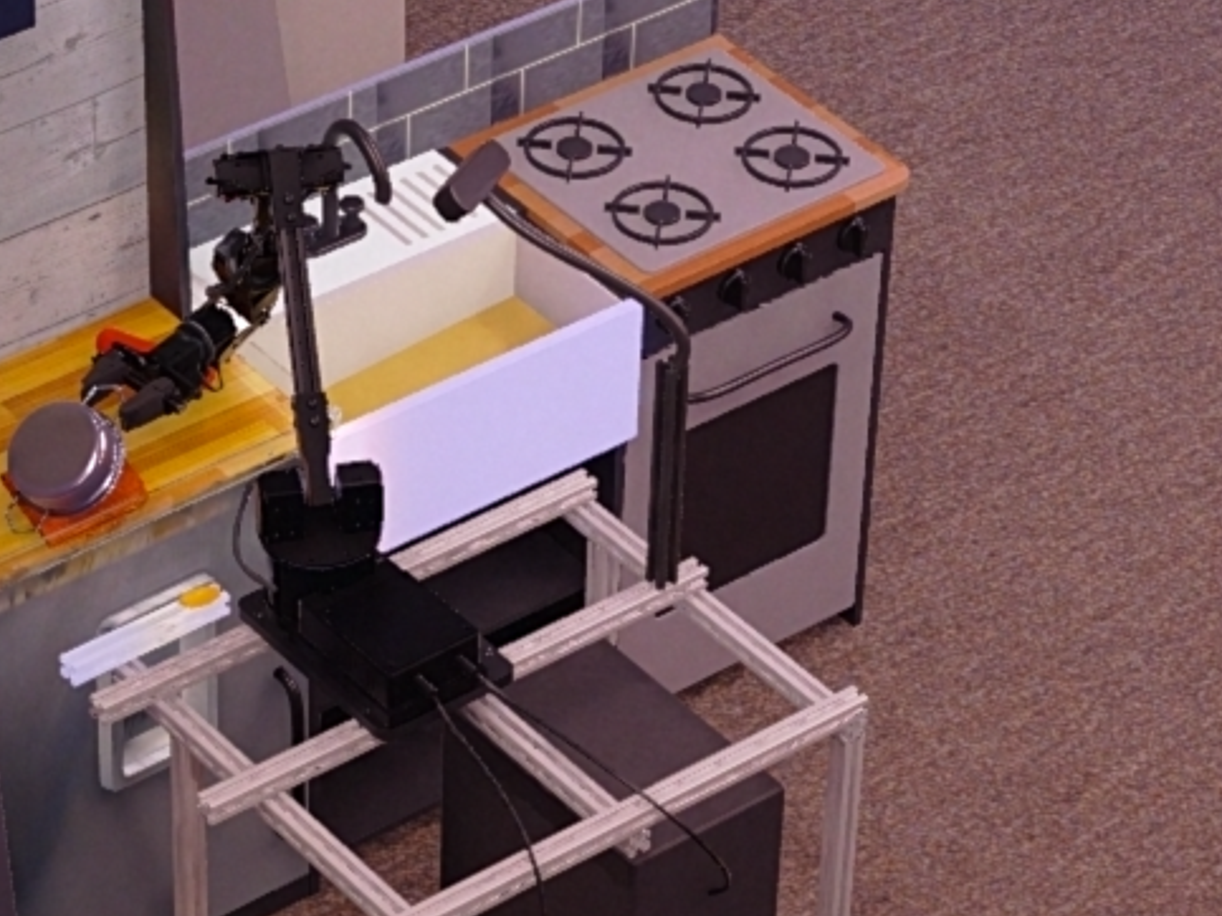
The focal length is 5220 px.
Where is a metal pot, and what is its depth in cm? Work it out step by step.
Location: (79, 474)
Opposite edges: (64, 400), (64, 518)
Size in pixels = 518 - 400 = 118 px
True size: about 9.5 cm
Distance = focal length * true size / size in pixels = 5220 * 9.5 / 118 = 420.3 cm
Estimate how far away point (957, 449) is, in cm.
522.7
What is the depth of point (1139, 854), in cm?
476.4
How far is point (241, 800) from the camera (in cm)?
399.2
